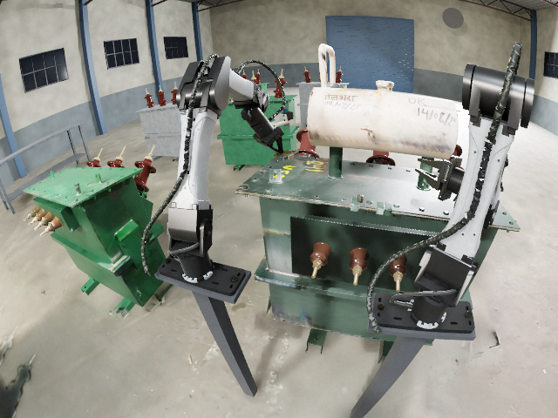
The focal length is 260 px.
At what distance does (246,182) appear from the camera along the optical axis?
84.7 centimetres

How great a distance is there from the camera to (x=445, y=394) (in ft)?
2.596

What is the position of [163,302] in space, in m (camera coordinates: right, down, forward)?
(-0.700, 0.568, 1.404)

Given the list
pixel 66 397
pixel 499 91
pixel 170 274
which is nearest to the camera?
pixel 499 91

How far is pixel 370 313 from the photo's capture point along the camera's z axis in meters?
0.373

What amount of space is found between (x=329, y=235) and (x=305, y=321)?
0.600 meters

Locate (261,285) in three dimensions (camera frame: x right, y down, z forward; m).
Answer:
(-0.102, 0.456, 1.510)

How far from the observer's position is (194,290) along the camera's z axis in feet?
1.647

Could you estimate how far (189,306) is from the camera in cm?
138.5

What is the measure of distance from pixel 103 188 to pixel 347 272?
3.272 ft

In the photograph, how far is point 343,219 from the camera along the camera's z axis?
0.777 metres

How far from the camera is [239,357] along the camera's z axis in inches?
28.76

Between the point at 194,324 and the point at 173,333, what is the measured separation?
0.429 ft

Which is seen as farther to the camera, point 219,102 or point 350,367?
point 350,367

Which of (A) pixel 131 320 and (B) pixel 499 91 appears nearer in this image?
(B) pixel 499 91

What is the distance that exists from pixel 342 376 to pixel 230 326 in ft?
2.236

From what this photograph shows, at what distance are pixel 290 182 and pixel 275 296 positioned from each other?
53.3cm

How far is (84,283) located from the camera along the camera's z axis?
1.516m

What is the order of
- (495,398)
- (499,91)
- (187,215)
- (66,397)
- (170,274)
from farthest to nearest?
(66,397)
(495,398)
(170,274)
(187,215)
(499,91)

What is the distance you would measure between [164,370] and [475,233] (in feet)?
4.416

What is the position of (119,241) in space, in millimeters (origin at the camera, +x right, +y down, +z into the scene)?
(-743, 153, 1056)

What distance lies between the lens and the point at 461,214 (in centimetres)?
28.9

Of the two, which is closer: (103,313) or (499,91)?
(499,91)
